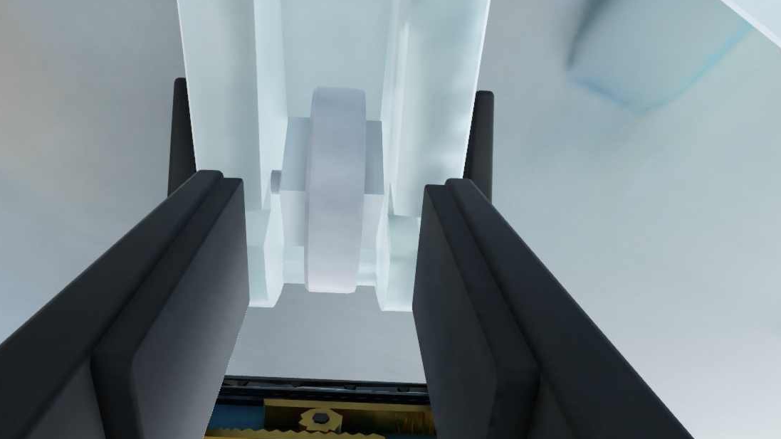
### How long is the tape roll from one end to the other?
3.6 cm

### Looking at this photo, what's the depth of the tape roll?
7.7 cm

